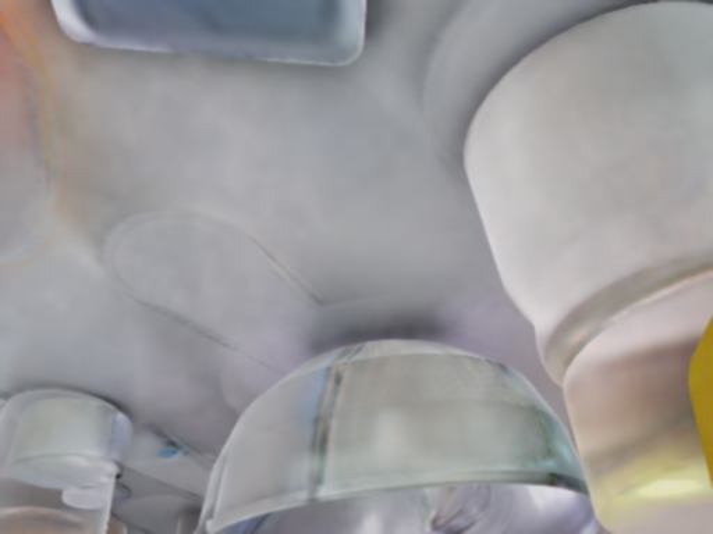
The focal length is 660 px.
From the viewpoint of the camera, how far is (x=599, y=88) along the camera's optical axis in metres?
0.17

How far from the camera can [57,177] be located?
23.3 cm

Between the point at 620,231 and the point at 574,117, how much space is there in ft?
0.12

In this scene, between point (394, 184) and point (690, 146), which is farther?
point (394, 184)

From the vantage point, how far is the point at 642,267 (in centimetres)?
14.1

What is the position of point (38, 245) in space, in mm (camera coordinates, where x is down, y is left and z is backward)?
(-9, 126, -263)

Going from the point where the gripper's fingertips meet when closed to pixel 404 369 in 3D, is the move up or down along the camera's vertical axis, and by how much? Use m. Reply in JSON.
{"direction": "down", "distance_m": 0.033}

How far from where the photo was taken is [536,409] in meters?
0.28

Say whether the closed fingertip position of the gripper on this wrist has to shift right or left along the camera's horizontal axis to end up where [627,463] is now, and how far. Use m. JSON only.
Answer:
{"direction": "right", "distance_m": 0.058}

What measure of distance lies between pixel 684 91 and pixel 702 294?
0.189ft

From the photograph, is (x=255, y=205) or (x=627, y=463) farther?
(x=255, y=205)

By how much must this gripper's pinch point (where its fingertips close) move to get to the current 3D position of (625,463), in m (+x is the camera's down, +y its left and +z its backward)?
(0.029, -0.057, -0.045)

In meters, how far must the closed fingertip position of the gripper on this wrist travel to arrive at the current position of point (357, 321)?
0.23

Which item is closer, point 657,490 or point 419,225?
point 657,490

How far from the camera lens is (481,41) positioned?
0.634ft

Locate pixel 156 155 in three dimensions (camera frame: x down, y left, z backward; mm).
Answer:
(-38, 68, -226)

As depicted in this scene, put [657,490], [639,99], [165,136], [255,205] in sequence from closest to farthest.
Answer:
[657,490] → [639,99] → [165,136] → [255,205]

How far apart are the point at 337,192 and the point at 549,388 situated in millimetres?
196

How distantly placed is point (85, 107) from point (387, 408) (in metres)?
0.15

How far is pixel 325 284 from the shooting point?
288 millimetres

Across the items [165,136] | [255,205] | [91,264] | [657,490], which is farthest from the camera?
[91,264]

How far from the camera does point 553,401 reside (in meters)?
0.38

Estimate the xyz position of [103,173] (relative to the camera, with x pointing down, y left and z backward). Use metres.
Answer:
(-0.033, 0.088, -0.232)

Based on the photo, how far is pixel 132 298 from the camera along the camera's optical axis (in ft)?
0.96

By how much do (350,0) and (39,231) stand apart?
0.516ft

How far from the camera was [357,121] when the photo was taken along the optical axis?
216mm

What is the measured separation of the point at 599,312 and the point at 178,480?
394 millimetres
